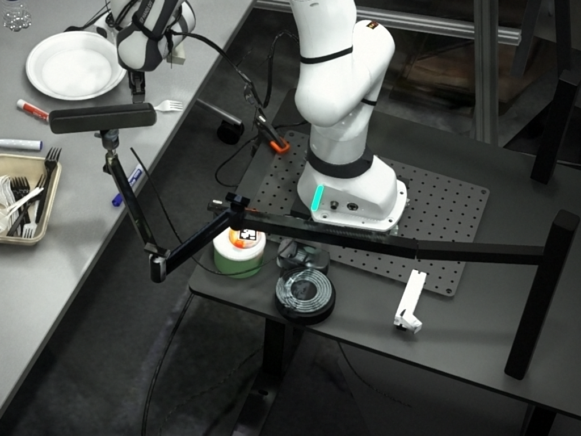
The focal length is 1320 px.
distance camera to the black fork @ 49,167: 2.7 metres
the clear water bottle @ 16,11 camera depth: 3.0 metres
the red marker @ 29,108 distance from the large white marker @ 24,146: 0.1 metres
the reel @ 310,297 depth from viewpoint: 2.6 metres
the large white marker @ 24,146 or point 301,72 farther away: The large white marker @ 24,146
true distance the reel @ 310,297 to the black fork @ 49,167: 0.6 metres
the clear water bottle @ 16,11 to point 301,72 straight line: 0.9 metres
